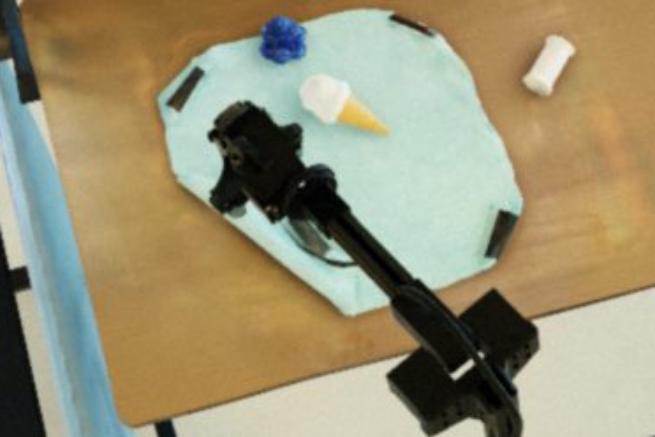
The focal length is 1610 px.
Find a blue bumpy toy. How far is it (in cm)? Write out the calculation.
Position in the image: (284, 44)
Opposite edges: (282, 17), (282, 65)
Span in the image = 65 − 17 = 48 px
Real span ≈ 4.5 cm
Depth = focal length × real span / span in the image = 1610 × 4.5 / 48 = 150.9 cm
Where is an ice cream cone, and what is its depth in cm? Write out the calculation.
Position in the image: (319, 96)
Opposite edges: (304, 81), (377, 132)
Span in the image = √((377 − 304)² + (132 − 81)²) = 89 px
Real span ≈ 8.5 cm
Depth = focal length × real span / span in the image = 1610 × 8.5 / 89 = 153.8 cm
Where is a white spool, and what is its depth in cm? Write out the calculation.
Position in the image: (555, 48)
Opposite edges: (533, 91), (564, 38)
Span in the image = √((564 − 533)² + (91 − 38)²) = 61 px
Real span ≈ 5.7 cm
Depth = focal length × real span / span in the image = 1610 × 5.7 / 61 = 150.4 cm
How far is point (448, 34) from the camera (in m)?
1.566
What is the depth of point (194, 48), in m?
1.564
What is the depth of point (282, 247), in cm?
148.3
